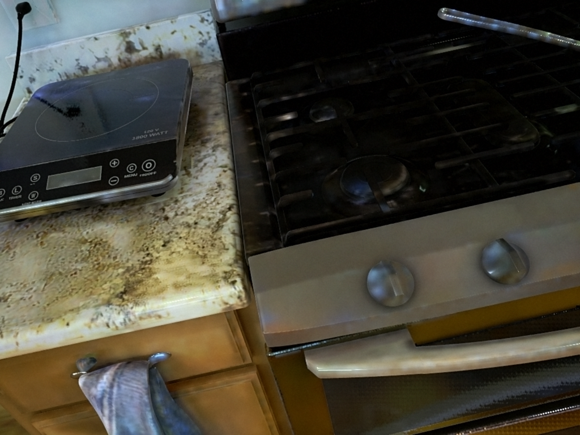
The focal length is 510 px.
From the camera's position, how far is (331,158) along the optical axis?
0.75m

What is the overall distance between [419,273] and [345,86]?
1.593ft

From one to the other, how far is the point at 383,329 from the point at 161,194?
13.98 inches

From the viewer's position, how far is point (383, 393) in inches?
25.31

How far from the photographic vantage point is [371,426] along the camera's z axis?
69.4cm

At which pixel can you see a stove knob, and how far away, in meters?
(515, 265), 0.492 meters

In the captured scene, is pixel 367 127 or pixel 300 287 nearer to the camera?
pixel 300 287

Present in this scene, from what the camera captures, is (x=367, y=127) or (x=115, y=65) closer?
(x=367, y=127)

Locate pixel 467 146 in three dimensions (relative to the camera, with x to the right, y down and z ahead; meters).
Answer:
(0.224, -0.089, 0.645)

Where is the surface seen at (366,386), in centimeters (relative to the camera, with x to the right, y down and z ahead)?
(9.3, 20.7, 62.5)

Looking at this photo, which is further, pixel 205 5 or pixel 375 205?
pixel 205 5

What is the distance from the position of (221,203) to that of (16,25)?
0.62m

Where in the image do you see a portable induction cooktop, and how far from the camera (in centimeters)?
[107,139], 73.0 centimeters

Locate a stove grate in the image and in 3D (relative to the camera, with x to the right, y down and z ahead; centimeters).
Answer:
[502,45], at (35.3, -28.5, 84.5)

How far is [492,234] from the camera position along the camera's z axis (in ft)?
1.77

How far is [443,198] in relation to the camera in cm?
57.5

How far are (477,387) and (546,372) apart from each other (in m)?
0.09

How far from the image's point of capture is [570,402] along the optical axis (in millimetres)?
746

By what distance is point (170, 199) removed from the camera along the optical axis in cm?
70.2

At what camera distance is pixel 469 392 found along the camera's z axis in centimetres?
67.5
